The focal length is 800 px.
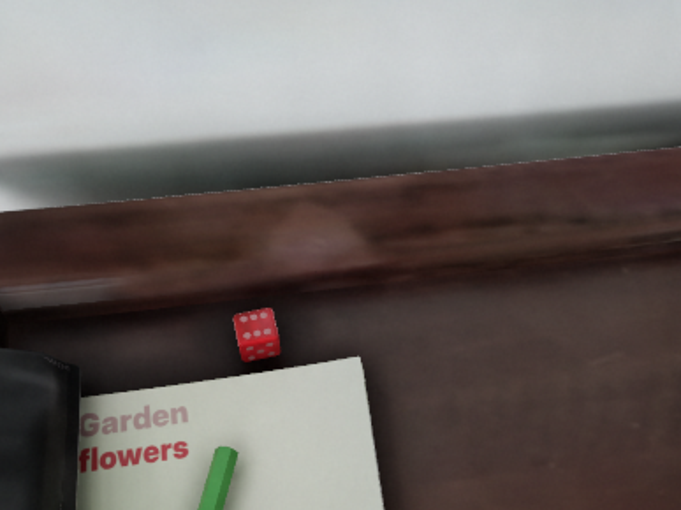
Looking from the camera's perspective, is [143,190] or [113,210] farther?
[143,190]

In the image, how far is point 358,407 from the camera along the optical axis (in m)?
0.27

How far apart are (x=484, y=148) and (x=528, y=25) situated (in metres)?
0.07

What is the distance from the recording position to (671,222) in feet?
1.02

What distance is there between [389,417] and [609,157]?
0.440 ft

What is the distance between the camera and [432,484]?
267mm

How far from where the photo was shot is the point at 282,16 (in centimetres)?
28.8

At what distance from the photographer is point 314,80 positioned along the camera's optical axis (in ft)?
1.03

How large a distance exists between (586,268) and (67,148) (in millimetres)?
212

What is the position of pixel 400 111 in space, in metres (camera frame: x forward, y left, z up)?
(0.332, -0.025, 0.059)

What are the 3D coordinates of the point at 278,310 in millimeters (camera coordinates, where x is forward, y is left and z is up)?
(306, 23, -21)

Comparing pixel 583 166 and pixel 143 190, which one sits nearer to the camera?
pixel 583 166

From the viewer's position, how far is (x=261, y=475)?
26.1cm

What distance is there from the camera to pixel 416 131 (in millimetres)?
343

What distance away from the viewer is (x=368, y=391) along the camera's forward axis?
287mm

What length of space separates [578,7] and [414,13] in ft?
0.20

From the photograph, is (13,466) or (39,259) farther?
(39,259)
